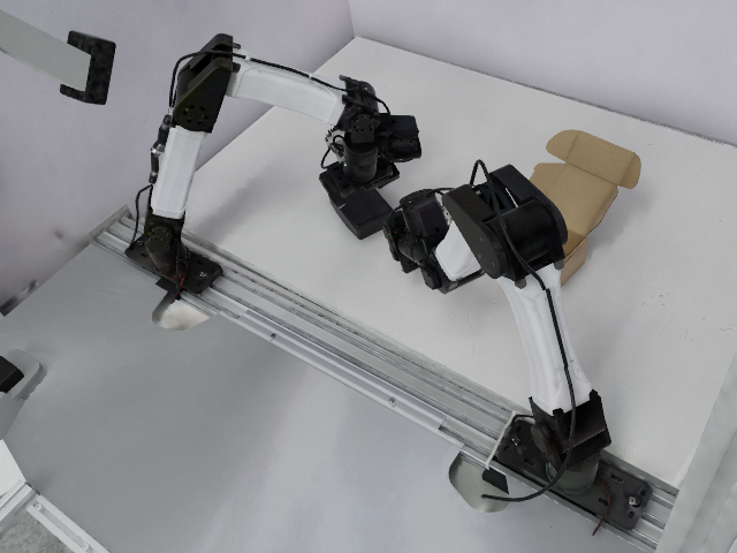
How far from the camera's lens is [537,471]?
3.368 ft

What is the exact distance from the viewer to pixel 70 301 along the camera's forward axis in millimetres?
1378

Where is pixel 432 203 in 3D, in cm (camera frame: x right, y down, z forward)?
(9.4, -10.7, 110.0)

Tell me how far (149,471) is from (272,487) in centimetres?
19.6

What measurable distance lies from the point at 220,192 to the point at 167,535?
72.4 cm

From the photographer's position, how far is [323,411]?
1.15m

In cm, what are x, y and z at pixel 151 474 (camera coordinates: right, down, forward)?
(-32.4, 29.5, 112.2)

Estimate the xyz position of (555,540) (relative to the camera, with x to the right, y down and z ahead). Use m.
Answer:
(0.244, 0.344, 0.978)

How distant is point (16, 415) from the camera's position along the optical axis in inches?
48.19

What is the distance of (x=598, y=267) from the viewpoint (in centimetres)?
128.1

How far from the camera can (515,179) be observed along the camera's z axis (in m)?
0.88

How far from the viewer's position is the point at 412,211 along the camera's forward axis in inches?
43.77

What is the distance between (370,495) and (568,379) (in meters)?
0.34

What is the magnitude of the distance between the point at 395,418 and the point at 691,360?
0.46 m

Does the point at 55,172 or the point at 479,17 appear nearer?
the point at 55,172

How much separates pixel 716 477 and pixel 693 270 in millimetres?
992

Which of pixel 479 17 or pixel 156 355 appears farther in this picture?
pixel 479 17

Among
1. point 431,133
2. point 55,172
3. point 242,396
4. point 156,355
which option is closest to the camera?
point 242,396

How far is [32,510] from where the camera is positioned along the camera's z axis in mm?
1104

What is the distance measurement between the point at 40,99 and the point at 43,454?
588 mm

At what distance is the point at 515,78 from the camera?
5.490 feet

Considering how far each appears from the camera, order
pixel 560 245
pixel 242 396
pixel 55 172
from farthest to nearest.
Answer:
pixel 55 172
pixel 242 396
pixel 560 245

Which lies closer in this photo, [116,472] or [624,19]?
[116,472]
